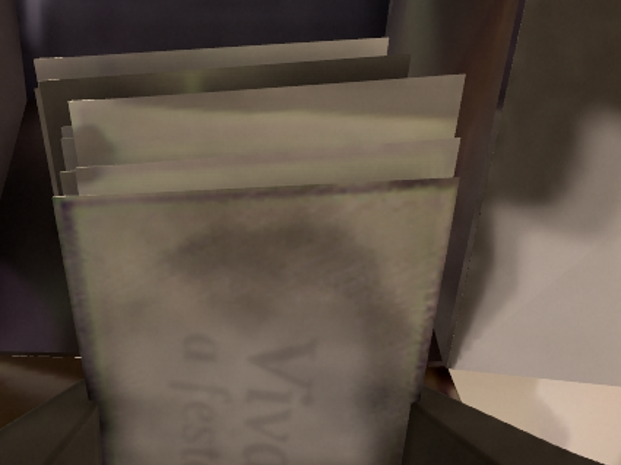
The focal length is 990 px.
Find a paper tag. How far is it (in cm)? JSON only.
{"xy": [206, 404], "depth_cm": 8.9}
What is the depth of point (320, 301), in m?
0.082
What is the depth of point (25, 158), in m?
0.184
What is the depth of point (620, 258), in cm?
12.3
